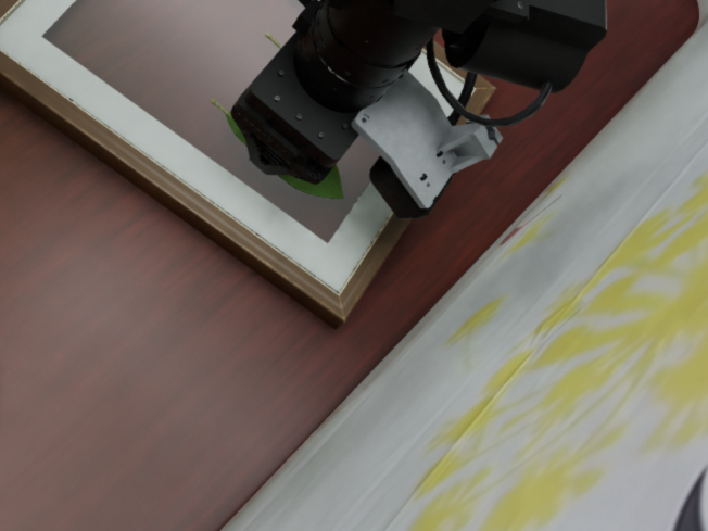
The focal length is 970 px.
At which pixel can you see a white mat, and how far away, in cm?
(101, 103), 64.3 cm

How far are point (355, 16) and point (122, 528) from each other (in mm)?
334

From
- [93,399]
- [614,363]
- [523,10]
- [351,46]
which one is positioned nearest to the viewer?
[614,363]

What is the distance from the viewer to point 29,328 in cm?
60.5

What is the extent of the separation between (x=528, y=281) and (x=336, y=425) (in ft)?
0.529

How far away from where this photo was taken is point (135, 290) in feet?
2.079

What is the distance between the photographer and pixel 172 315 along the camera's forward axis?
637mm

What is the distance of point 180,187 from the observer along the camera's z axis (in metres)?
0.641

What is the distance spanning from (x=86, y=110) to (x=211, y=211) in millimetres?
105

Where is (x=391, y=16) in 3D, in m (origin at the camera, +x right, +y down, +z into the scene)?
(0.018, -0.119, 0.465)

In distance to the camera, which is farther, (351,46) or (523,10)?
(351,46)

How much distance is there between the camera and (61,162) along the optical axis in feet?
2.110

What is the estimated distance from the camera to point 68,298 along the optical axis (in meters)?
0.618

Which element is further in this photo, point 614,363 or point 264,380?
point 264,380

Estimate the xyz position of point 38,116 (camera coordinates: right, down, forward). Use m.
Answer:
(-0.211, -0.100, 0.647)

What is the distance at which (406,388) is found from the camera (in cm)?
54.6

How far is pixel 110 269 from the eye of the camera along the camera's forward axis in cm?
63.2

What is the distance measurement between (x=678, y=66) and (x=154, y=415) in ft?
1.519
